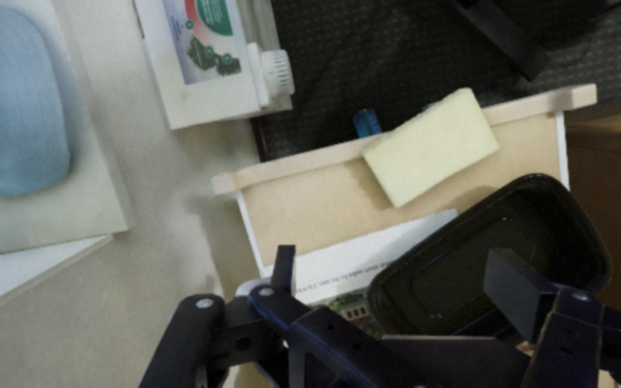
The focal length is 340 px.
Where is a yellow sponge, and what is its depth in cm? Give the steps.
Position in the image: (449, 148)
Edge pixels: (377, 178), (483, 116)
Apparent size = √((483 - 377)² + (178 - 116)²) = 123 px
Actual size ≈ 11.5 cm
Depth = focal length · actual size / apparent size = 340 · 11.5 / 123 = 31.8 cm
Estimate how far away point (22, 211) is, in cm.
30.9
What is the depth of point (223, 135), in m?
0.702
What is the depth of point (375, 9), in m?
0.966
